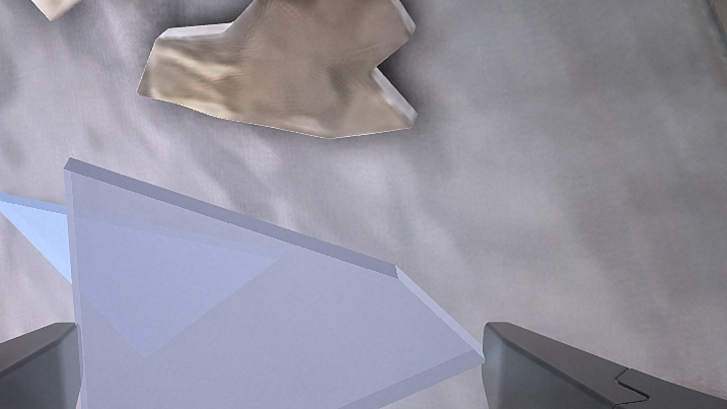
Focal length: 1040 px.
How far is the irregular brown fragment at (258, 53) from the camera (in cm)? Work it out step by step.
Actual size ≈ 5.1 cm
Opposite edges: (150, 53), (392, 53)
Size in the image = 392 - 150 = 242 px
Distance from the camera = focal length · actual size / size in the image = 1040 · 5.1 / 242 = 21.9 cm
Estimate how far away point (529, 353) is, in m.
0.15
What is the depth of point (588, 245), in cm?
20.9
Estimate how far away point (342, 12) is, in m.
0.20
